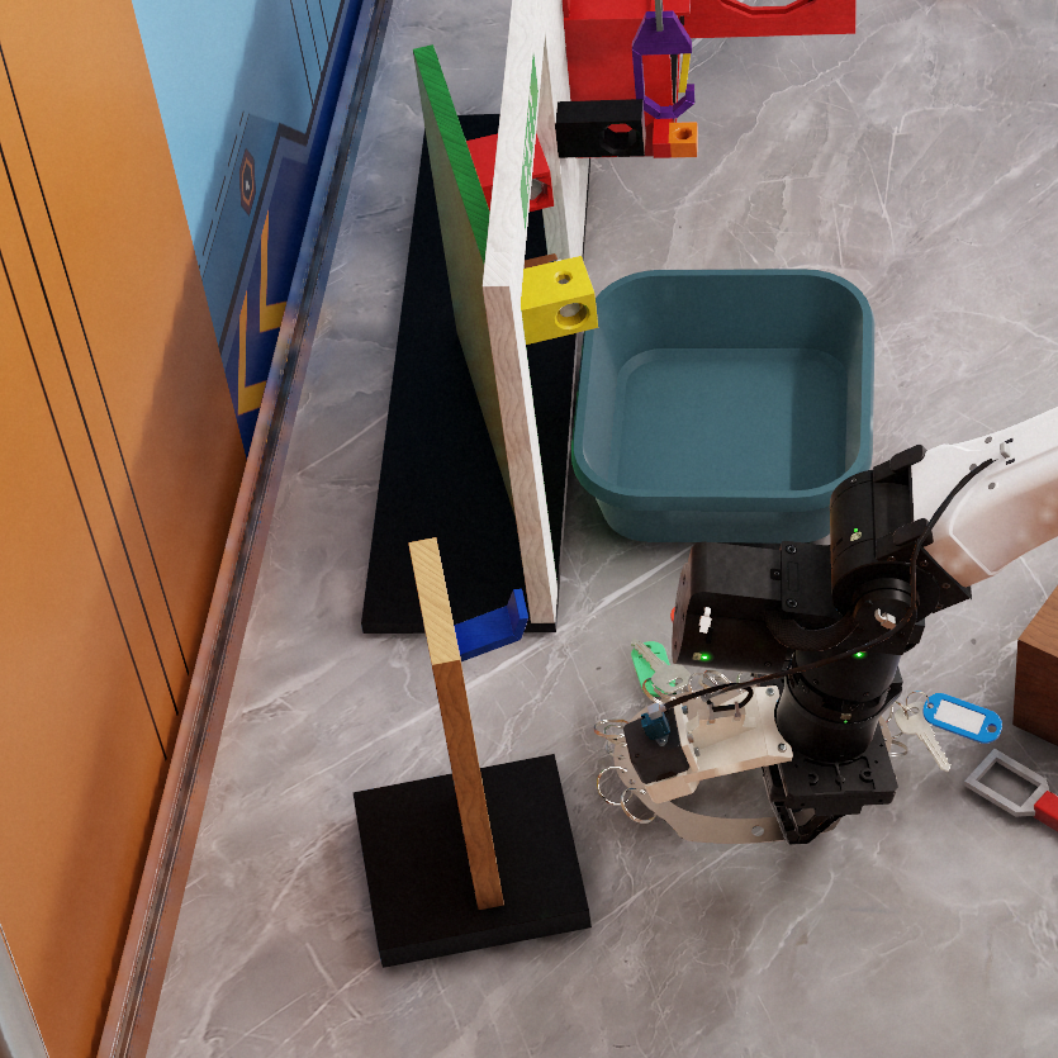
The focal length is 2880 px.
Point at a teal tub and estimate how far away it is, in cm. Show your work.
Location: (736, 379)
Opposite edges: (576, 403), (874, 407)
Size in the image = √((874 − 576)² + (407 − 403)²) = 298 px
True size ≈ 19.9 cm
Distance = focal length × true size / size in the image = 2880 × 19.9 / 298 = 192.3 cm
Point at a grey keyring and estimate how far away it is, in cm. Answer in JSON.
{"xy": [711, 828], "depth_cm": 174.4}
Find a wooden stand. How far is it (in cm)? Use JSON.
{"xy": [441, 898], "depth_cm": 176.4}
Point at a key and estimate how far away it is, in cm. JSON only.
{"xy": [961, 725], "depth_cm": 177.2}
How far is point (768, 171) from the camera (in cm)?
218.1
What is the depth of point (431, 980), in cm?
175.3
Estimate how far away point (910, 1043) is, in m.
1.69
